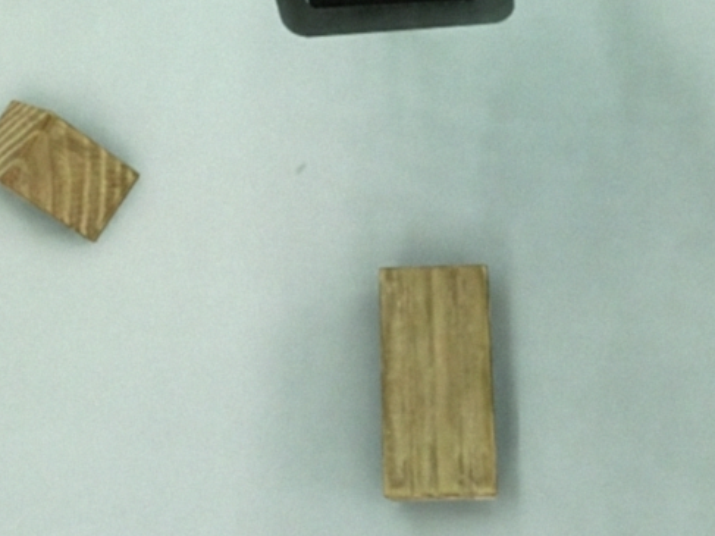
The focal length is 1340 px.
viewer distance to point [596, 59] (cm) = 39
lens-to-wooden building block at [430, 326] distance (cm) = 35
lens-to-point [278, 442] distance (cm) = 38
